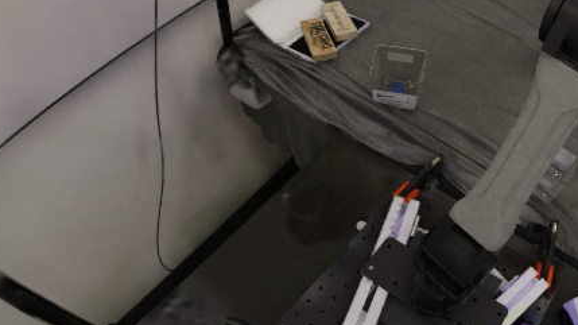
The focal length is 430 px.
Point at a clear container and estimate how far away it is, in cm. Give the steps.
Location: (403, 96)
Opposite edges: (367, 73), (424, 81)
Apparent size = sqrt((424 - 367)^2 + (81 - 73)^2) = 58 px
Real size: about 10.8 cm
Depth = focal length * real size / apparent size = 430 * 10.8 / 58 = 80.1 cm
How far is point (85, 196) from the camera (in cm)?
88.7
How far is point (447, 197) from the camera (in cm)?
67.5
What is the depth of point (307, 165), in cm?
75.0
